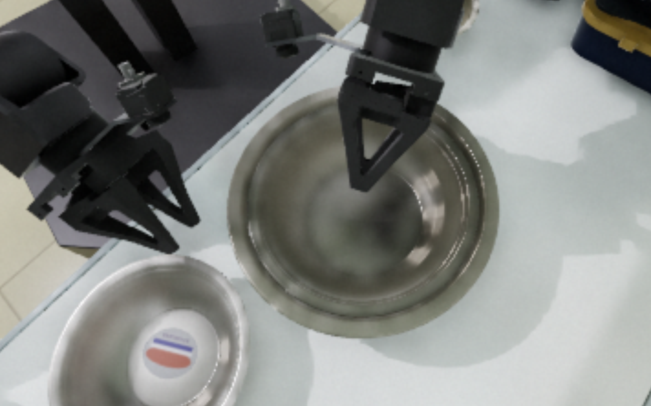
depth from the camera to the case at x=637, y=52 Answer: 44.5 cm.
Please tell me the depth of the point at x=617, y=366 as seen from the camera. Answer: 38.8 cm.
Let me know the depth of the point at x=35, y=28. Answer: 92.0 cm.
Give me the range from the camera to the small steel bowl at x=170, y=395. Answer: 42.8 cm.
